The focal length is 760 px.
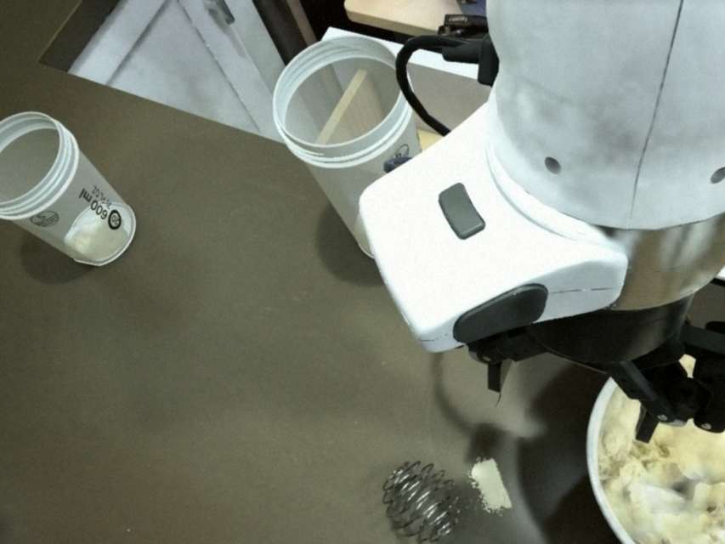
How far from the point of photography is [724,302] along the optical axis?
55.7cm

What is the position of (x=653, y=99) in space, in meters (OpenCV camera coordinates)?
(0.067, -0.040, 0.176)

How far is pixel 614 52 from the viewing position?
16.9 centimetres

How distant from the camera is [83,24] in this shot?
0.893 metres

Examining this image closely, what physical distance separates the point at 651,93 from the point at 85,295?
620mm

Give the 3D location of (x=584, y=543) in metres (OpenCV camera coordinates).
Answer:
(0.148, 0.182, 0.513)

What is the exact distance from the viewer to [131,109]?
78.6cm

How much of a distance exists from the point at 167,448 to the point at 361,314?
191mm

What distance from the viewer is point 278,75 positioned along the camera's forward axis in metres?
1.311

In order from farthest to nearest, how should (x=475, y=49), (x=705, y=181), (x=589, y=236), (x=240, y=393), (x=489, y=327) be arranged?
(x=240, y=393), (x=475, y=49), (x=489, y=327), (x=589, y=236), (x=705, y=181)

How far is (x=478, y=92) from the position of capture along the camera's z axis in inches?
30.34

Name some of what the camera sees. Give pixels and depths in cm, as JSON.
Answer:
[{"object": "white bowl", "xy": [596, 427], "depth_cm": 47.9}, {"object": "silver wire whisk ball", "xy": [394, 472], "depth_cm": 53.1}, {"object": "short clear cup", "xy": [21, 149], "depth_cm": 66.0}]

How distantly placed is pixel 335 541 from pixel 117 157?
0.437m

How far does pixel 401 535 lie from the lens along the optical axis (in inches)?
21.41

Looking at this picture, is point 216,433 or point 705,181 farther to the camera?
point 216,433

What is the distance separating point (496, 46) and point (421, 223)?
0.225 feet

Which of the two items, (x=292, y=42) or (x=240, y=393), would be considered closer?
(x=240, y=393)

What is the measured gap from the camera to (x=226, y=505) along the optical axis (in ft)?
1.917
